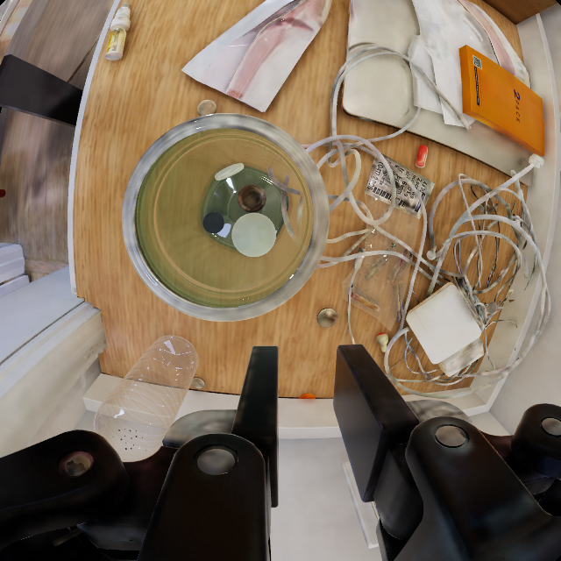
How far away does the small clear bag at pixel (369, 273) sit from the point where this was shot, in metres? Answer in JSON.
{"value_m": 0.278}

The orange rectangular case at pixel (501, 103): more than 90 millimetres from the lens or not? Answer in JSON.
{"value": true}

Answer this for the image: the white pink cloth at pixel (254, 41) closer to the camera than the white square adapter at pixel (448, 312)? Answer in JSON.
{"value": true}

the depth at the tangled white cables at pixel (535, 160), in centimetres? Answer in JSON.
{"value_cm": 21.0}

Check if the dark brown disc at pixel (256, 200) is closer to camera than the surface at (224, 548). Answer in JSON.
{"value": false}

